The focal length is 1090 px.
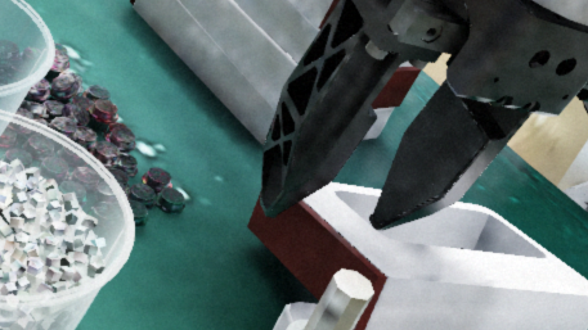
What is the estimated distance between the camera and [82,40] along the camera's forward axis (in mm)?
419

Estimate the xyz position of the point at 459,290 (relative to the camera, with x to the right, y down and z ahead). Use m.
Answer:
(0.049, 0.037, 0.317)

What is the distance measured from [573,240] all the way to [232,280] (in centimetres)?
17.3

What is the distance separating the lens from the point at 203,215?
35.9 centimetres

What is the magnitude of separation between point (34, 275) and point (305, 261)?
0.099 metres

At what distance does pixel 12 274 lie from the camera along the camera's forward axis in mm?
246

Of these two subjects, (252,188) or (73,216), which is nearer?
(73,216)

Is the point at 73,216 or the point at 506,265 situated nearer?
the point at 73,216

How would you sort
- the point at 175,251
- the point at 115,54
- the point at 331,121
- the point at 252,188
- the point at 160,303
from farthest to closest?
the point at 115,54 > the point at 252,188 > the point at 175,251 > the point at 160,303 > the point at 331,121

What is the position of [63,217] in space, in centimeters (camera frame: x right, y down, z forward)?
(-5.8, 1.3, 27.3)

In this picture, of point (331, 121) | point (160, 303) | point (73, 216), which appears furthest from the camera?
point (160, 303)

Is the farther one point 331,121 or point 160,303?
point 160,303

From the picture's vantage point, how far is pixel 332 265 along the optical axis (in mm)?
315

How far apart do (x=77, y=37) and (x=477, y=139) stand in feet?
0.578

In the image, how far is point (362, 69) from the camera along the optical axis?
0.281 metres

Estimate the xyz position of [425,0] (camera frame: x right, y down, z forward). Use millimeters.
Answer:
(32, -40, 264)

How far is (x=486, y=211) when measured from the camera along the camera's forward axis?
0.401 metres

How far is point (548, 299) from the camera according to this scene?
340 millimetres

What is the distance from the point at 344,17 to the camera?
0.926ft

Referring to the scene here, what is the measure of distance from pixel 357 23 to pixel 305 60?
0.058 ft

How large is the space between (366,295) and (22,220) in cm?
9.6

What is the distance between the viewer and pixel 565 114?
203.2cm

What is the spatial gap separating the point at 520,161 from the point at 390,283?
0.203m
